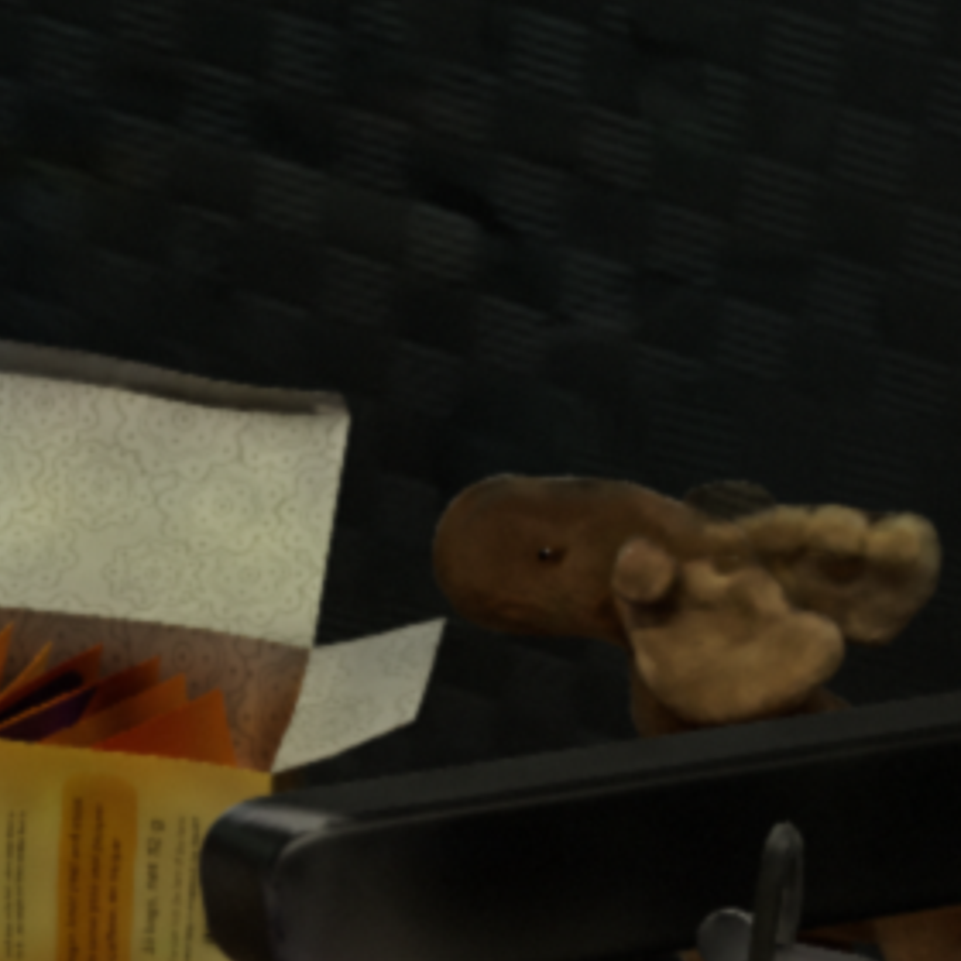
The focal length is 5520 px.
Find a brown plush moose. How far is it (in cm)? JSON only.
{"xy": [698, 592], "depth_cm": 133.9}
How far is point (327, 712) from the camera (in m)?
1.414
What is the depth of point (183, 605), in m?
1.455
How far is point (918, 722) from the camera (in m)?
0.861
